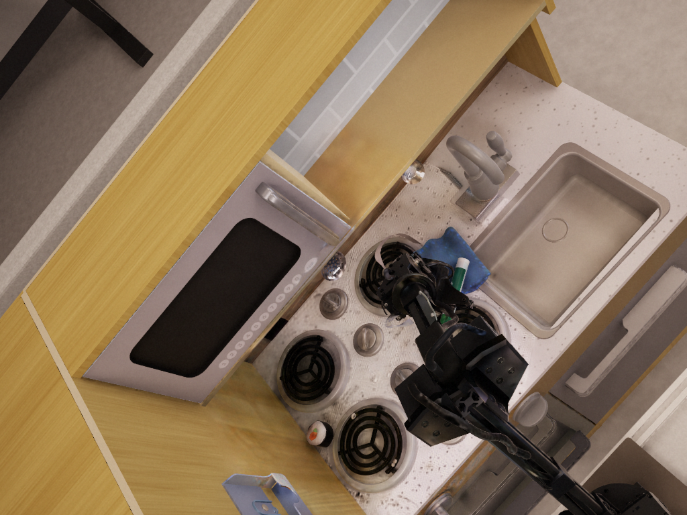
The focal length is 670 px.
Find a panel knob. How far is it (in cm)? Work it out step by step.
Location: (533, 416)
Opposite edges: (521, 425), (545, 399)
Span in the image = sqrt((545 - 521)^2 + (425 - 399)^2) = 35 px
Physical span ≈ 5.1 cm
Depth = focal length * physical span / span in the image = 670 * 5.1 / 35 = 97.6 cm
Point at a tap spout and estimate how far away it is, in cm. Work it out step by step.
Location: (466, 159)
Opposite edges: (449, 136), (497, 185)
Span in the image = sqrt((497 - 449)^2 + (185 - 136)^2) = 69 px
Physical span ≈ 9.2 cm
Depth = focal length * physical span / span in the image = 670 * 9.2 / 69 = 89.3 cm
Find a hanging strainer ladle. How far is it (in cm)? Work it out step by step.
Location: (339, 273)
Opposite edges: (325, 279), (344, 257)
Span in the image = sqrt((344 - 325)^2 + (279 - 257)^2) = 29 px
Physical span ≈ 4.9 cm
Depth = focal length * physical span / span in the image = 670 * 4.9 / 29 = 113.2 cm
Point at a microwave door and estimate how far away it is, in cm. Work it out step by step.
Location: (241, 241)
Opposite edges: (144, 390), (305, 193)
Span in the image = sqrt((305 - 144)^2 + (390 - 193)^2) = 254 px
Physical span ≈ 30.2 cm
Depth = focal length * physical span / span in the image = 670 * 30.2 / 254 = 79.7 cm
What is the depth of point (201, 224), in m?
0.693
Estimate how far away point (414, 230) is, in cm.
108.7
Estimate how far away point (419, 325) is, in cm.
64.8
